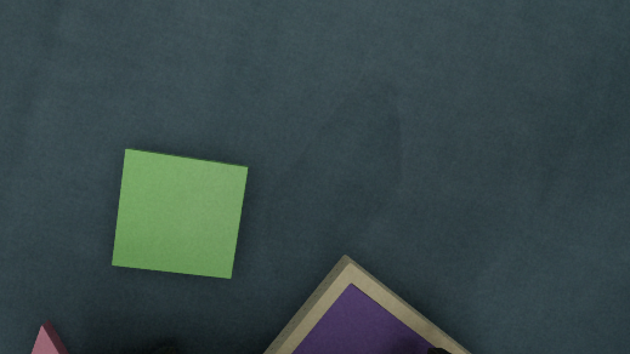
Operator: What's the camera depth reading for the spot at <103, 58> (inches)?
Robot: 4.1 in
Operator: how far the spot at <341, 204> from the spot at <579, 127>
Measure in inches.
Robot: 4.0 in
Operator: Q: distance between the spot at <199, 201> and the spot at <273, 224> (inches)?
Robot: 1.1 in
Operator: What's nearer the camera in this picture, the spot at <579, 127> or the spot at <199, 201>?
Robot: the spot at <199, 201>
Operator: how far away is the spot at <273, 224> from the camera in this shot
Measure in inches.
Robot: 4.9 in
